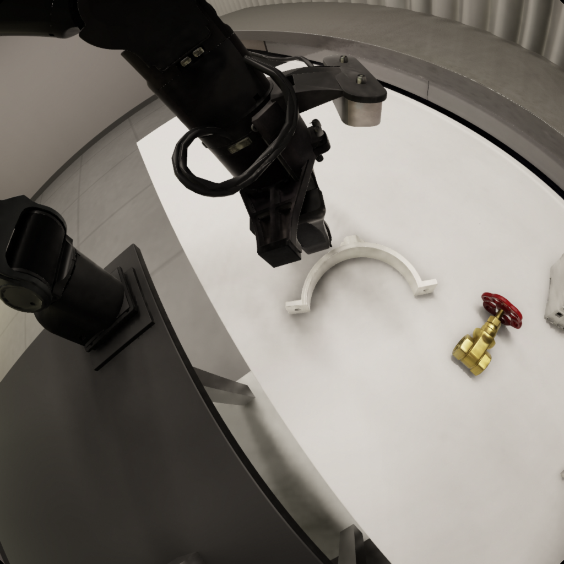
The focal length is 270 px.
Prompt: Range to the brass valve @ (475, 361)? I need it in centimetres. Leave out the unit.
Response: 19.0

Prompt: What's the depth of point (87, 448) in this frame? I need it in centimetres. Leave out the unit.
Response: 23.2

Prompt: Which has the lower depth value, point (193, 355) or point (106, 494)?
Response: point (106, 494)

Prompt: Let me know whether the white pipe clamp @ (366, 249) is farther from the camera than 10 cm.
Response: Yes.

